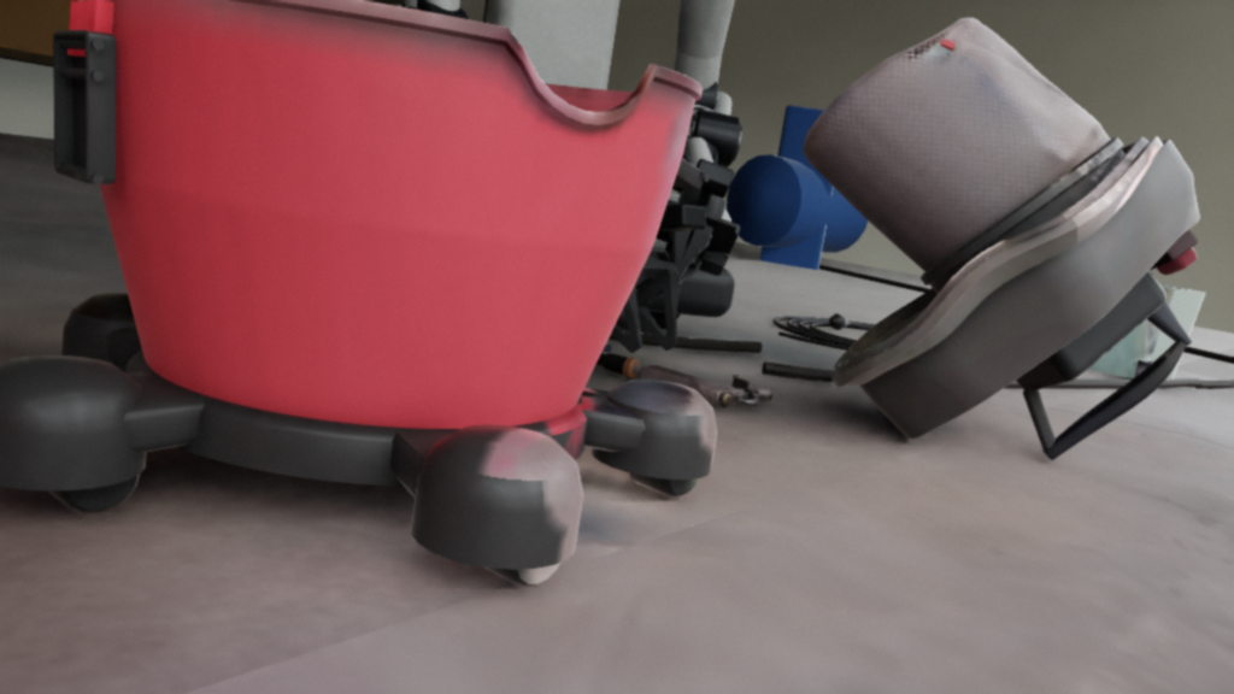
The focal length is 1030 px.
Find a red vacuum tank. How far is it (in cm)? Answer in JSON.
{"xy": [321, 212], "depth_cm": 46.7}
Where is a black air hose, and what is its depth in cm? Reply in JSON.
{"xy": [722, 346], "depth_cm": 131.5}
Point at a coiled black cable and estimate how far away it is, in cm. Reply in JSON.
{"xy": [838, 321], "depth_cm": 176.8}
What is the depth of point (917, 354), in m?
0.863
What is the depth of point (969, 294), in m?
0.804
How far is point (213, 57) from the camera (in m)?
0.456
